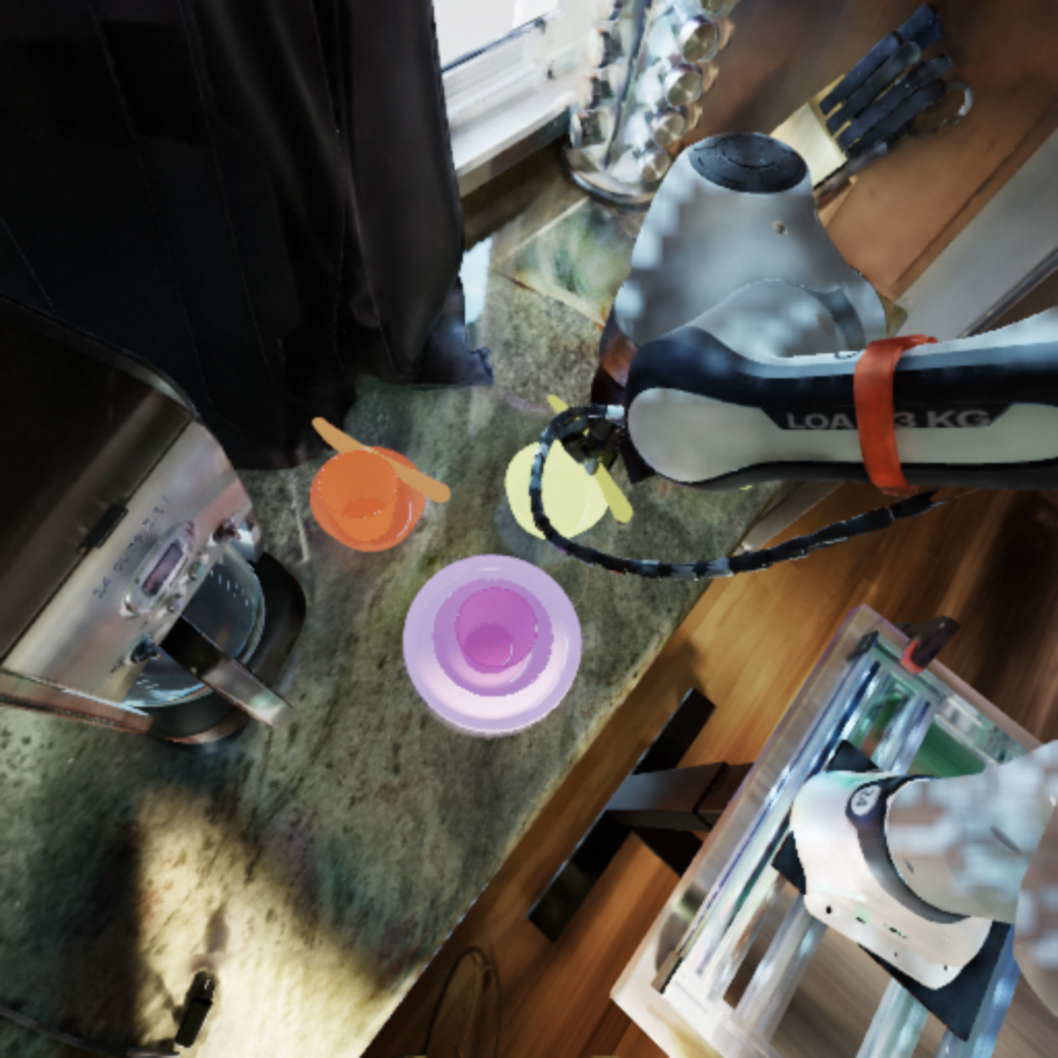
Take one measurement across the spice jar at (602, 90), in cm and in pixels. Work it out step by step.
Real size ~ 6.1 cm
Edge pixels: (577, 90), (619, 90)
Size in the image = 619 - 577 = 42 px
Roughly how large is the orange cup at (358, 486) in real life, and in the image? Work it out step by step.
Real size ~ 9.2 cm
Edge pixels: (338, 456), (388, 530)
Size in the image = sqrt((388 - 338)**2 + (530 - 456)**2) = 89 px
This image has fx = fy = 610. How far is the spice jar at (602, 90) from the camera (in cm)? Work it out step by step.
Distance from the camera = focal length * real size / size in the image = 610 * 6.1 / 42 = 88.6 cm
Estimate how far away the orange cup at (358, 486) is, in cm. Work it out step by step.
Distance from the camera = focal length * real size / size in the image = 610 * 9.2 / 89 = 63.1 cm
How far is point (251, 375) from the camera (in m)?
0.66
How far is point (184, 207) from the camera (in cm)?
50.1
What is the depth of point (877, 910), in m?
0.60
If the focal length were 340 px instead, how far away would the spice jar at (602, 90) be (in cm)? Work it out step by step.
Distance from the camera = focal length * real size / size in the image = 340 * 6.1 / 42 = 49.4 cm
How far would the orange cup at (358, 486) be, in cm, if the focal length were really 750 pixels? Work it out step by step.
Distance from the camera = focal length * real size / size in the image = 750 * 9.2 / 89 = 77.5 cm
